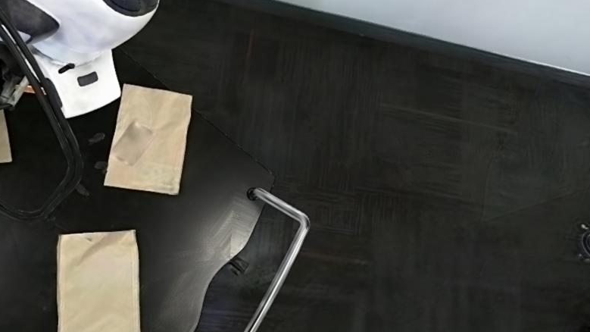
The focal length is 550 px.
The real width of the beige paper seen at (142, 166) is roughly 105 mm.
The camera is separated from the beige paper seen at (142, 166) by 829 mm.
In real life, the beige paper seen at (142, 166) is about 163 mm long.
